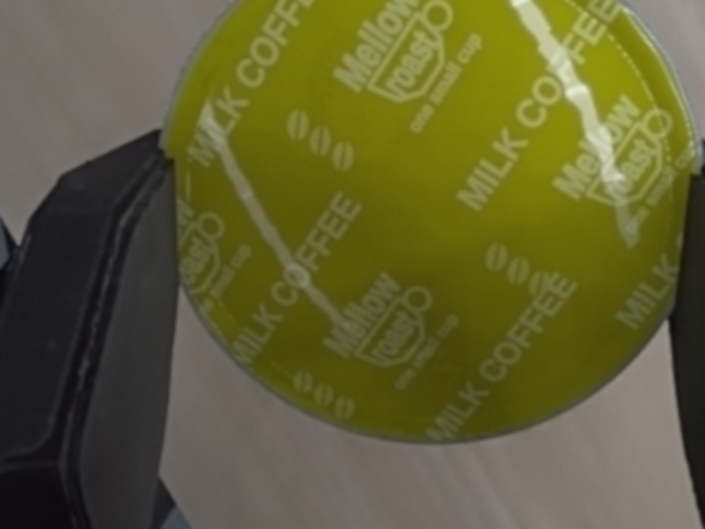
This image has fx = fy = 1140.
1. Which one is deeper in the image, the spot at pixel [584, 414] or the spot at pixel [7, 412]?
the spot at pixel [584, 414]
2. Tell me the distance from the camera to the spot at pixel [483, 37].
104 millimetres
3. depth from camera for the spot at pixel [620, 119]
106 millimetres
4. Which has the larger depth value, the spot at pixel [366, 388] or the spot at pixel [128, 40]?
the spot at pixel [128, 40]
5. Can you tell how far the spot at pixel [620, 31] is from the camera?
104 millimetres
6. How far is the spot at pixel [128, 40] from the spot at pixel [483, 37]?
131 millimetres
